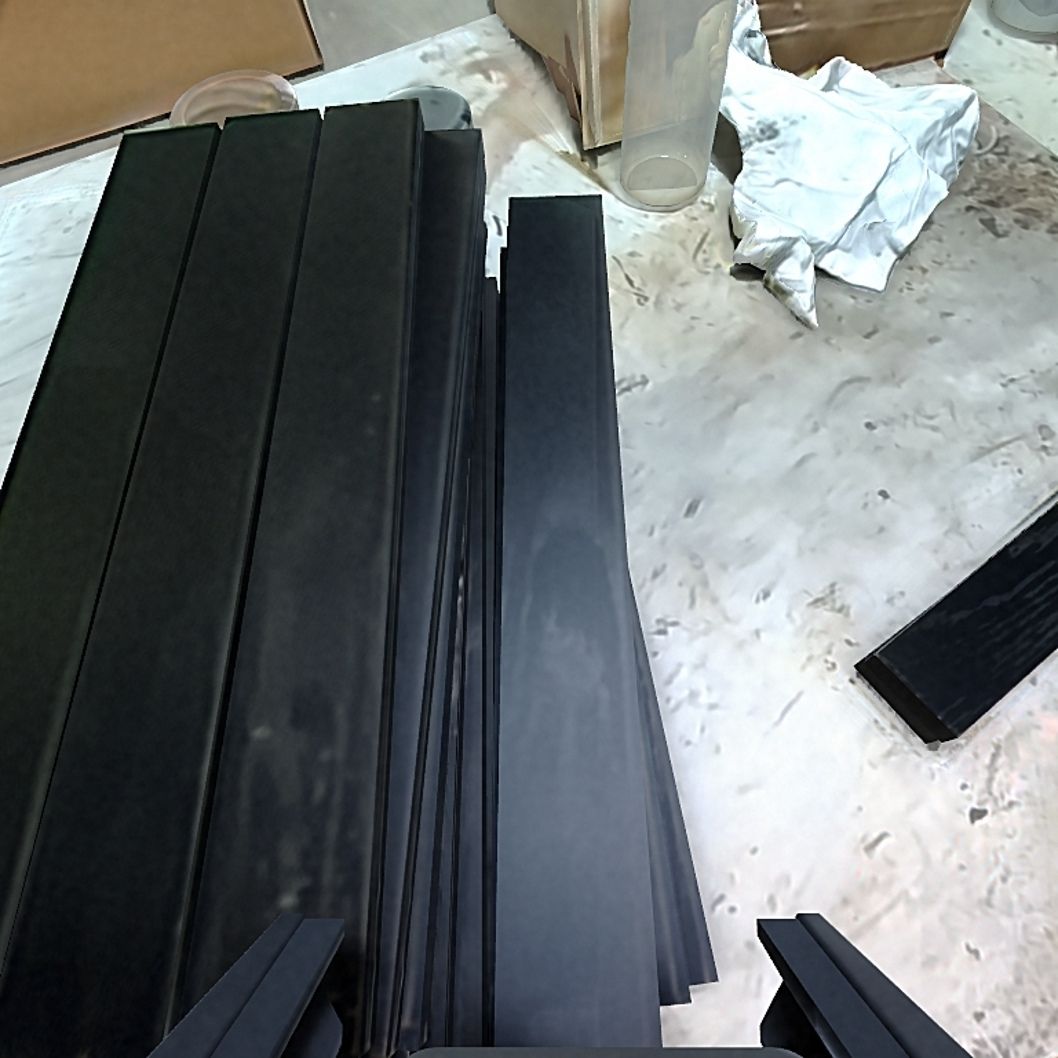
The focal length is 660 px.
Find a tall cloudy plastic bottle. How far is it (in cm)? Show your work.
Pixel: (660, 161)
Edge pixels: (624, 98), (720, 105)
Size in pixels = √((720 − 624)² + (105 − 98)²) = 96 px
Actual size ≈ 6.5 cm
Depth = focal length × actual size / size in pixels = 660 × 6.5 / 96 = 44.7 cm
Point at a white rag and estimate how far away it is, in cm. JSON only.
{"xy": [857, 201], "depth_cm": 44.4}
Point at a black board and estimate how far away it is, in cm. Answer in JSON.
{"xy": [543, 971], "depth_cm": 19.7}
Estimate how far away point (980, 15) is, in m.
0.607
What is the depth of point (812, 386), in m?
0.429
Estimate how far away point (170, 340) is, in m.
0.276
